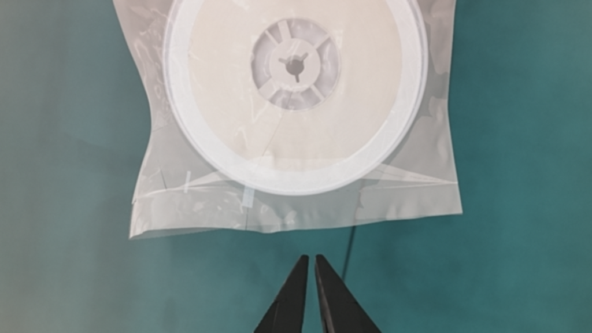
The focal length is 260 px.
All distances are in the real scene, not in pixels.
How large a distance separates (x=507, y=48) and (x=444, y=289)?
0.610 feet

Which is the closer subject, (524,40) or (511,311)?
(524,40)

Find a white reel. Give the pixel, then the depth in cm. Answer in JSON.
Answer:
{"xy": [170, 39], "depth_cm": 17.6}

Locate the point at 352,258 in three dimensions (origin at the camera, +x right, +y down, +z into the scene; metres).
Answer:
(0.045, 0.072, 0.206)

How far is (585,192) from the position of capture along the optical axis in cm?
20.0

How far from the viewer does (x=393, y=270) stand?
8.17 inches

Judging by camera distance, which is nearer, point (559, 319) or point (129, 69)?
point (129, 69)

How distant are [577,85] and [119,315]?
15.32 inches

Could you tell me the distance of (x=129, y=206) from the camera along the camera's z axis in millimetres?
201

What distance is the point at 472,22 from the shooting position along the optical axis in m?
0.186

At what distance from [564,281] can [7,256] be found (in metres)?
0.439

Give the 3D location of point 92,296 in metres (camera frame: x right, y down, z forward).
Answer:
(-0.162, 0.103, 0.210)

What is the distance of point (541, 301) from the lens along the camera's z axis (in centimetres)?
21.1

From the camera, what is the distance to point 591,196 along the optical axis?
0.658ft

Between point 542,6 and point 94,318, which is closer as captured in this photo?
point 542,6

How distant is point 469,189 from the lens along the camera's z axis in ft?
0.656

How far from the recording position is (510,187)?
20.0 cm

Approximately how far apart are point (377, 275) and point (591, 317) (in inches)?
6.99
